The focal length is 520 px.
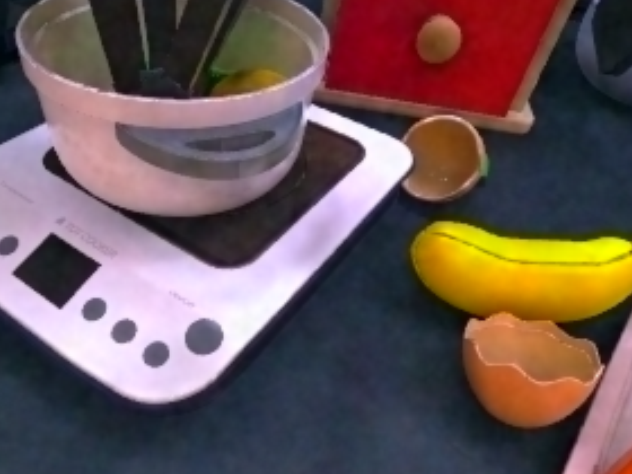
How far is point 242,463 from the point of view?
0.548ft

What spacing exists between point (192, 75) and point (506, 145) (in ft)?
0.80

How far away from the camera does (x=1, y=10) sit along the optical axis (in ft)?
1.08

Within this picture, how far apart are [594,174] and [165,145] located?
0.28 metres

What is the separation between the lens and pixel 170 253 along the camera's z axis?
18.6 centimetres

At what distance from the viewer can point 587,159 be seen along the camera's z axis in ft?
1.16

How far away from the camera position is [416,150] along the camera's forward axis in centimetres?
30.1

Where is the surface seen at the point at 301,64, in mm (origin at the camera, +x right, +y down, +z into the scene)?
(-11, -71, 227)

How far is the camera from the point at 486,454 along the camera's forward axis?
188 mm

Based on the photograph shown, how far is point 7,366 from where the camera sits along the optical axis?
0.573 ft

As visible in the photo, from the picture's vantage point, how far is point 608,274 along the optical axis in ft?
0.72

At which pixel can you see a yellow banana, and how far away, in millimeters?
[475,281], 215 millimeters

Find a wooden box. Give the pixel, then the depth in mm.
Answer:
(463,21), 318 mm

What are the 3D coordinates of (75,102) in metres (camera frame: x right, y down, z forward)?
(-0.078, -0.042, 0.157)
